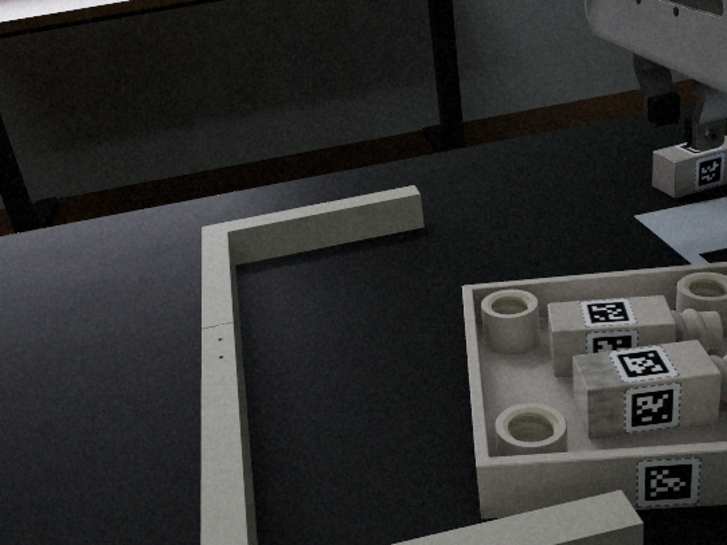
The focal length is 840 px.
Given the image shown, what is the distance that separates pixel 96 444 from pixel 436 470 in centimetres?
19.4

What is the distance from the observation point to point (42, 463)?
1.511 ft

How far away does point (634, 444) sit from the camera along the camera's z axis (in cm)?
39.7

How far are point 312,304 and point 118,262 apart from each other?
19.8 cm

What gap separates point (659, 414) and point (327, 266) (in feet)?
0.955

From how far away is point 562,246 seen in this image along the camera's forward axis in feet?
1.967

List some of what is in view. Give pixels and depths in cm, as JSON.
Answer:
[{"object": "white threaded block", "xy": [676, 167], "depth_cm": 62.9}]

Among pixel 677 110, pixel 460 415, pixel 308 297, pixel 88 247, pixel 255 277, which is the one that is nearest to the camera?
pixel 460 415

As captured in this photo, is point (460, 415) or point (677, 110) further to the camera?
point (677, 110)

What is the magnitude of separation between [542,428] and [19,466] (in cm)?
28.3

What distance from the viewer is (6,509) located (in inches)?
16.97

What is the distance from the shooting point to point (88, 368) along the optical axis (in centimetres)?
54.3

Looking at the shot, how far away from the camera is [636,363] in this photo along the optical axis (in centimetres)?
40.3

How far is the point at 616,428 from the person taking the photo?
401 mm

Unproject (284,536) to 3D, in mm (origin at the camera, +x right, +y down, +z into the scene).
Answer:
(-37, 122, 386)

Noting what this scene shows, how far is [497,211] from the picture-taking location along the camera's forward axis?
2.190 feet

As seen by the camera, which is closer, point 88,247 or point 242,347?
point 242,347

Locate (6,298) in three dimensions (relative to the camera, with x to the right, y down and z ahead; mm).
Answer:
(-277, 20, 652)
